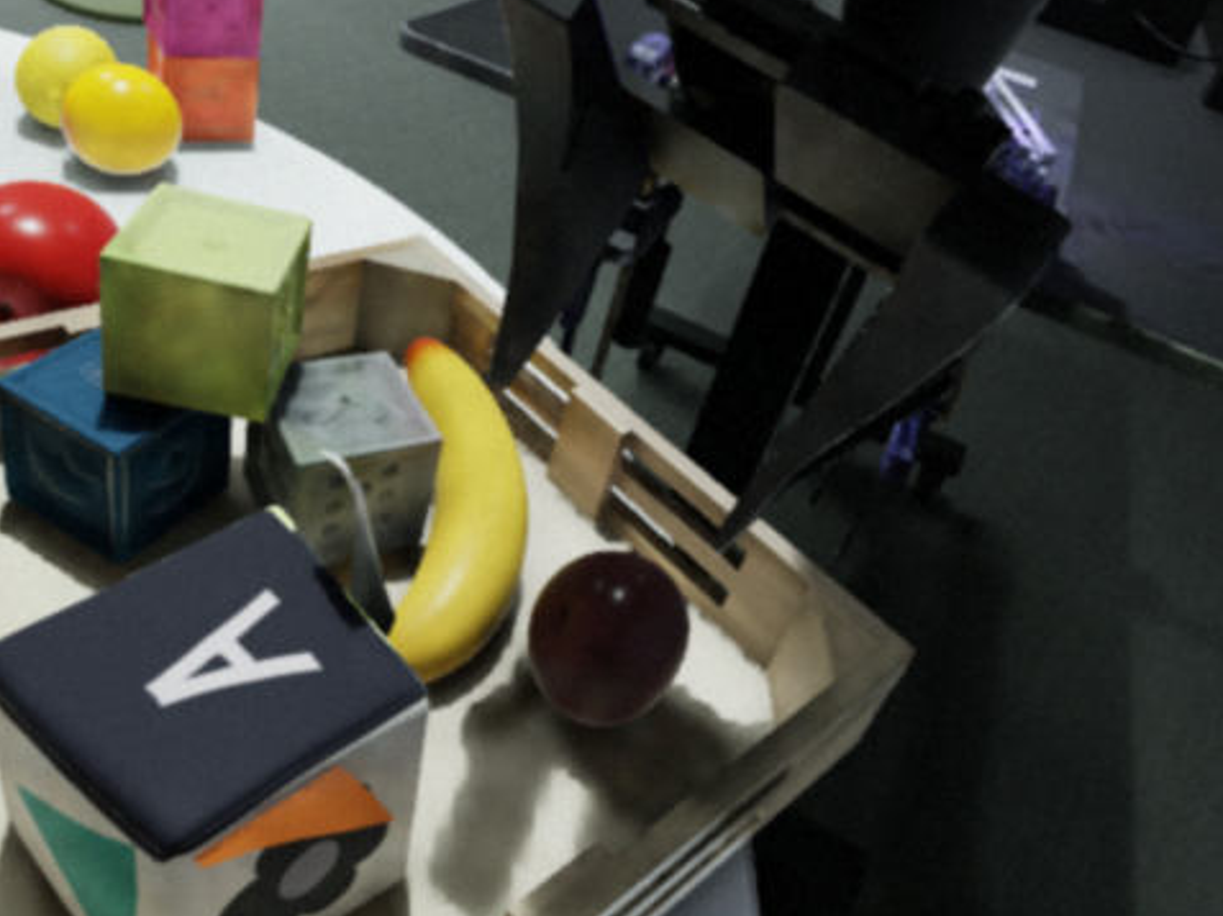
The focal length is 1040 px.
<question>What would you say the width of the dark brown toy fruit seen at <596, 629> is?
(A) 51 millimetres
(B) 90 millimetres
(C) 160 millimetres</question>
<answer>A</answer>
